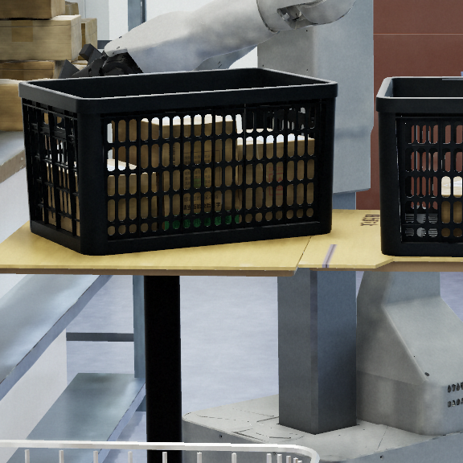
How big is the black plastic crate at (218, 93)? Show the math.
Actual span ≈ 54.2 cm
Edges: (25, 170), (334, 150)
Span in pixels = √((334 − 25)² + (170 − 150)²) = 310 px
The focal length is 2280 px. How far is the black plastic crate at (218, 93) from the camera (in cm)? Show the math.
Distance = focal length × actual span / span in pixels = 2280 × 54.2 / 310 = 398.6 cm
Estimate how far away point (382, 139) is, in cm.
370.7
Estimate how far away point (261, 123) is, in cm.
417.6
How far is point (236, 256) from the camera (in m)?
3.761
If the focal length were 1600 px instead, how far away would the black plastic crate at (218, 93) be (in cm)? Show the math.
Distance = focal length × actual span / span in pixels = 1600 × 54.2 / 310 = 279.7 cm
